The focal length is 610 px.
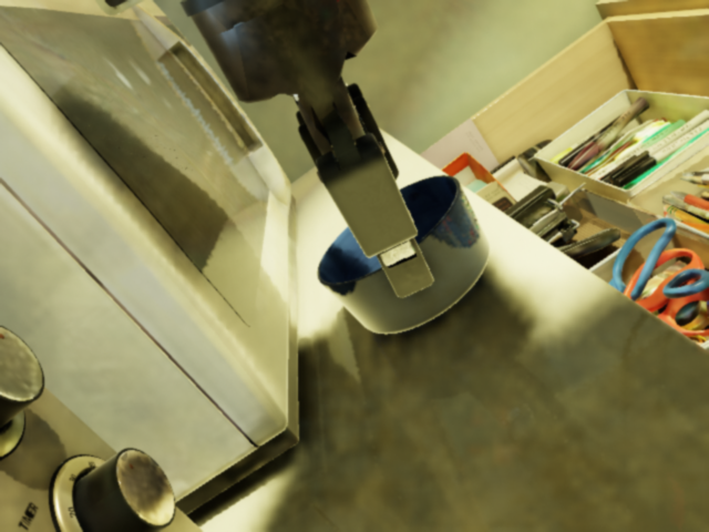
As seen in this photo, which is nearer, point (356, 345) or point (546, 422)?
point (546, 422)

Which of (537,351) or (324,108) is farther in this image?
(537,351)

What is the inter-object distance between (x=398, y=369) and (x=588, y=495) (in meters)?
0.147

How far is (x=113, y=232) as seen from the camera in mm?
273

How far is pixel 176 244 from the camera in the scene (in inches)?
12.26

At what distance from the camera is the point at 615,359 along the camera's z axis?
253 mm

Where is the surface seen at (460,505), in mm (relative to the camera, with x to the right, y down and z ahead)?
(42, 96, 242)

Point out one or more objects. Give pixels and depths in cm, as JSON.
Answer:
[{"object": "black marker", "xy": [629, 175], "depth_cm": 66.6}, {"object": "scissors", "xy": [625, 248], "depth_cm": 55.9}]

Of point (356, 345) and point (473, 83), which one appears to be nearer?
point (356, 345)

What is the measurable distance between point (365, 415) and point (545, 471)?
0.395 ft

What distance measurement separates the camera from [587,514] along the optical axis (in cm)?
20.6

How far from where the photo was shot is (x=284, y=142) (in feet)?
2.955

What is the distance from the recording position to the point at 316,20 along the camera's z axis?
9.67 inches

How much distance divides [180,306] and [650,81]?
79.1cm

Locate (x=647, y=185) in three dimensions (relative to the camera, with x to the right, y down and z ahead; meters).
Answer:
(0.304, -0.083, 0.630)

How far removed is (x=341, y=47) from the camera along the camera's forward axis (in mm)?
254

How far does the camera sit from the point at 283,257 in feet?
1.724

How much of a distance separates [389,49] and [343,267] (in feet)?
1.819
